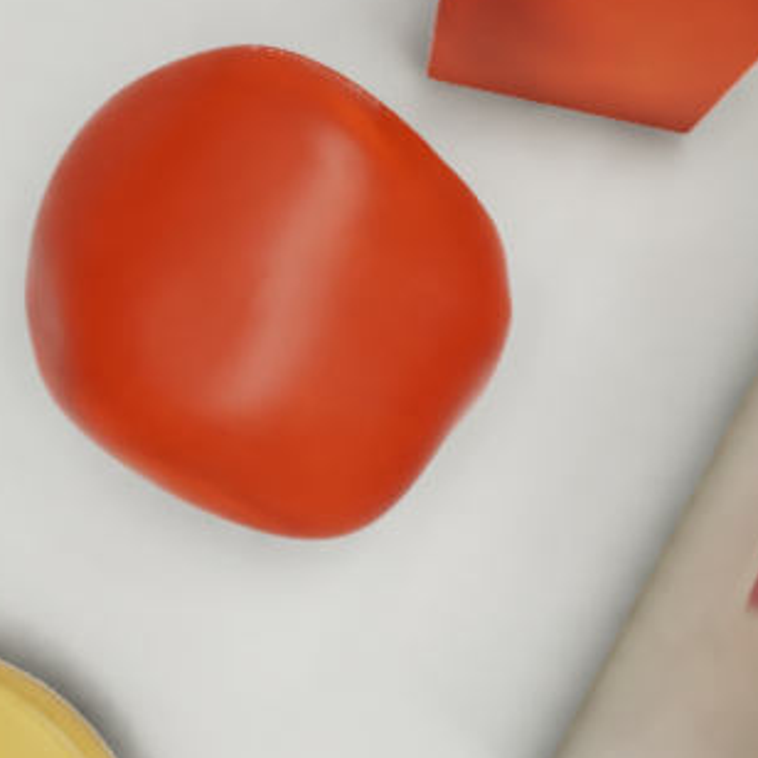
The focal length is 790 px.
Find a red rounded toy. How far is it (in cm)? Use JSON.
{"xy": [193, 269], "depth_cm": 7.7}
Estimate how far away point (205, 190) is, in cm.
7.6
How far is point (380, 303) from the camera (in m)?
0.079
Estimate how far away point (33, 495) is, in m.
0.125
